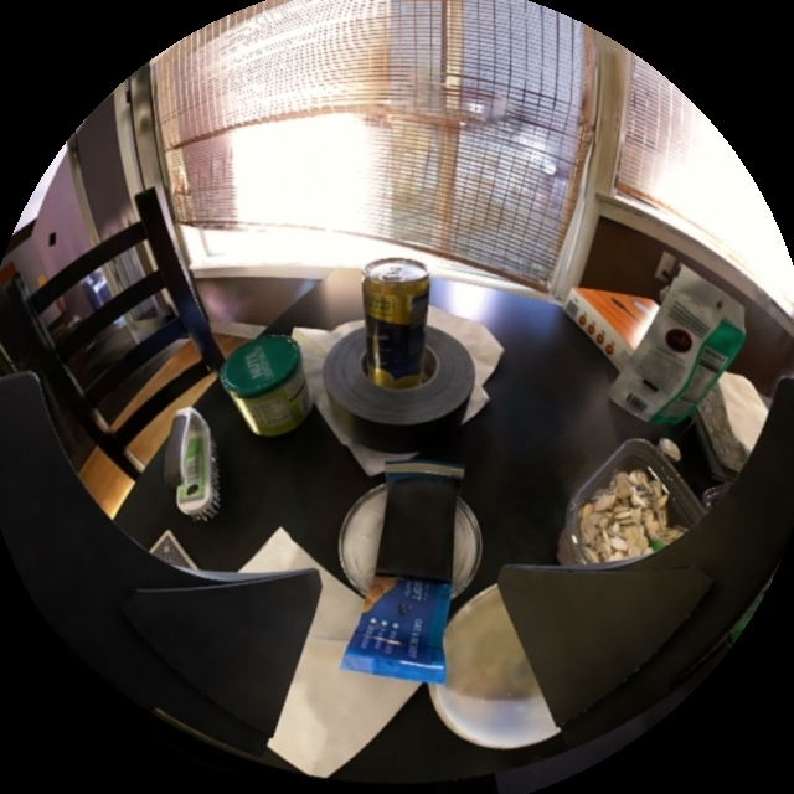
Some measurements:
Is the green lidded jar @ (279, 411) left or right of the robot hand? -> Left.
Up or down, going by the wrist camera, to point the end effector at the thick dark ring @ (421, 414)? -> Up.
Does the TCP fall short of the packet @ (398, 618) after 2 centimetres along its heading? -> No.
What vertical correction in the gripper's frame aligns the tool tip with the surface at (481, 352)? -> Up 6.8 centimetres.
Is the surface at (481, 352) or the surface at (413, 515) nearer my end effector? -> The surface at (413, 515).
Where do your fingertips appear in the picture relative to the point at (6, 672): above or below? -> Above.
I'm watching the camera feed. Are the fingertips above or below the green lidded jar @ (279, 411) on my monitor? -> Below.
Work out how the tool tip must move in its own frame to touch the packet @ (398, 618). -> Left 0.5 centimetres / down 4.1 centimetres / forward 0.8 centimetres.
